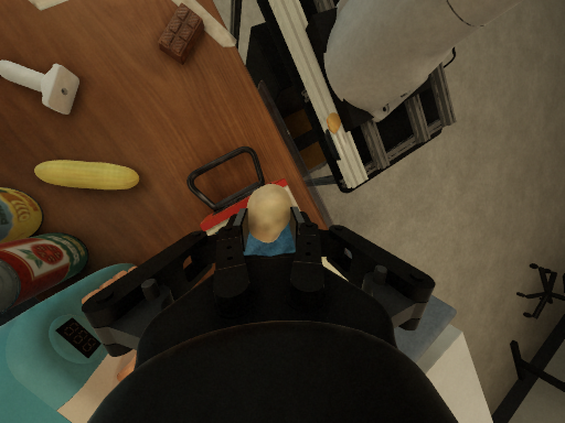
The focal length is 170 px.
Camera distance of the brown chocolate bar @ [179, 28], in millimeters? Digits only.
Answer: 226
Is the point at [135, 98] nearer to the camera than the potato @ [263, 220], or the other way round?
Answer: potato @ [263, 220]
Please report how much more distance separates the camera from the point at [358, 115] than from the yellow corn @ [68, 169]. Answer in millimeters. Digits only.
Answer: 101
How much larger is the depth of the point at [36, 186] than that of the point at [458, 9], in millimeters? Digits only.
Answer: 52
